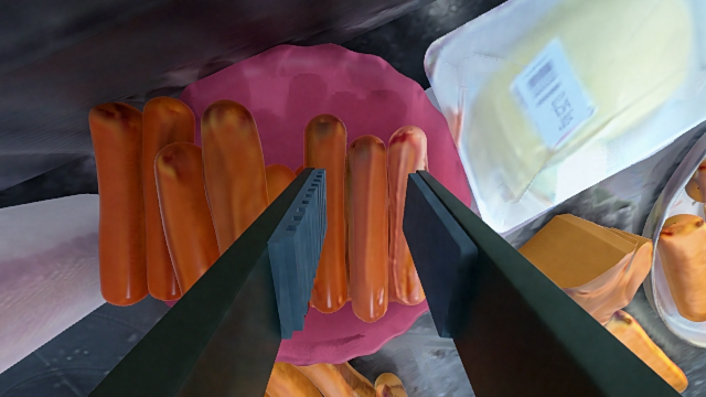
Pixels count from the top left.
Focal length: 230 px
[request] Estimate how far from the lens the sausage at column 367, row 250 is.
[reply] roughly 0.135 m
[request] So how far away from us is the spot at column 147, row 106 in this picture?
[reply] roughly 0.114 m
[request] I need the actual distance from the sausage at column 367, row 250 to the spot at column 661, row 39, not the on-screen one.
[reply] roughly 0.245 m
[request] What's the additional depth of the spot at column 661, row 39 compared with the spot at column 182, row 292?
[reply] roughly 0.035 m
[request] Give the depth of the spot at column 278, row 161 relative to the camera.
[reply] roughly 0.175 m
